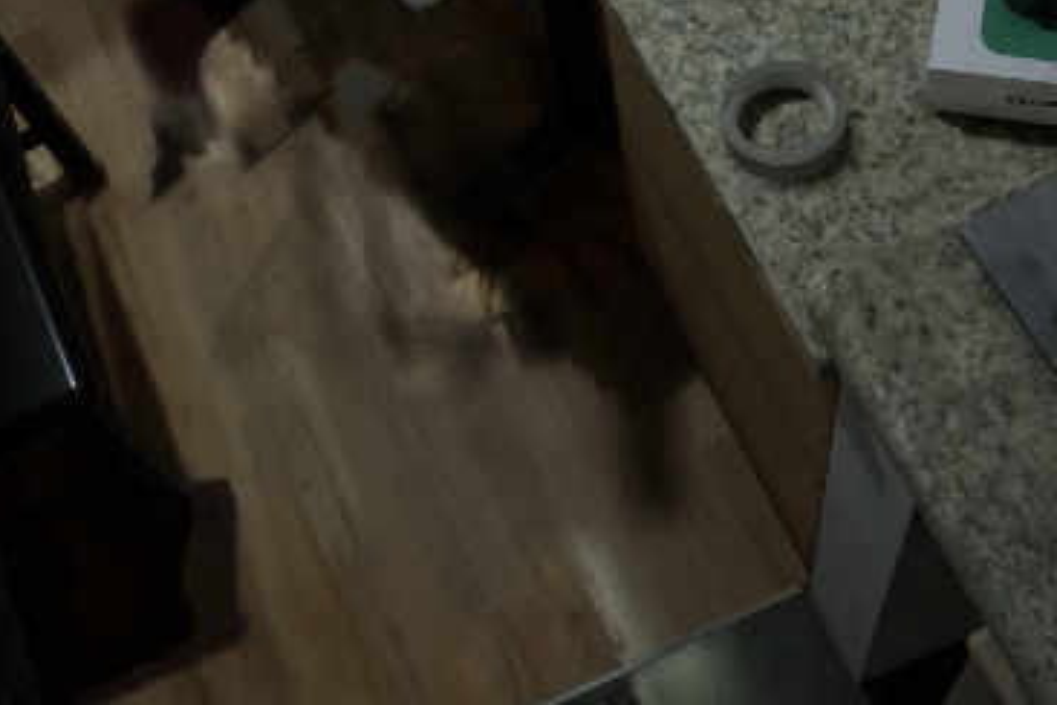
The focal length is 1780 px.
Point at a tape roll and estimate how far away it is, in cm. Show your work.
Location: (763, 73)
Opposite edges: (721, 121), (846, 121)
Size in pixels = 846 − 721 = 125 px
True size ≈ 9.8 cm
Depth = focal length × true size ÷ size in pixels = 1780 × 9.8 ÷ 125 = 139.6 cm
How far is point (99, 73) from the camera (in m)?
2.684
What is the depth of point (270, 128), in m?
2.582
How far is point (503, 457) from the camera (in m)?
2.309
